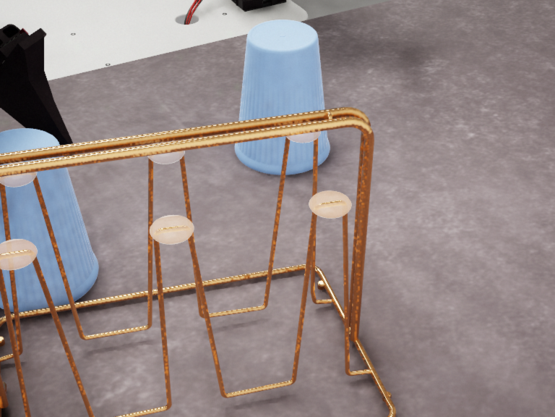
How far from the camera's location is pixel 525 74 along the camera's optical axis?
88.5 centimetres

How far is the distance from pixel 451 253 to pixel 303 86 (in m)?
0.170

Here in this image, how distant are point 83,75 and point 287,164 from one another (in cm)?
25.2

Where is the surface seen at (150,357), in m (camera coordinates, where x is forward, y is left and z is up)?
(0.592, 0.080, -0.094)

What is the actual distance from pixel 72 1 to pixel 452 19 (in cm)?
41.5

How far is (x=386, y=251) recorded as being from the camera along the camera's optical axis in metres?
0.676

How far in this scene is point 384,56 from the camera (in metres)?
0.914

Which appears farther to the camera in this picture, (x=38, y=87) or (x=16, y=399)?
(x=38, y=87)

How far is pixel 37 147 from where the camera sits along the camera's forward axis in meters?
0.597

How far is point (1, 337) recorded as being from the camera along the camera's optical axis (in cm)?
60.1

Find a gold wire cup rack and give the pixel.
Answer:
(15, 170)

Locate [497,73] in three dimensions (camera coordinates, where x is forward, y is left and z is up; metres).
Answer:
(0.887, -0.208, 0.128)

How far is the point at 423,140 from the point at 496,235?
134 mm

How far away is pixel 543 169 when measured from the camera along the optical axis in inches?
29.90

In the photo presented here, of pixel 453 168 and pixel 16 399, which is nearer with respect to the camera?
pixel 16 399

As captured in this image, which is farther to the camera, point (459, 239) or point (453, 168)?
point (453, 168)

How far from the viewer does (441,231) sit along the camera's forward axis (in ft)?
2.279

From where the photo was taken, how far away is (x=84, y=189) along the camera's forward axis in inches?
29.06
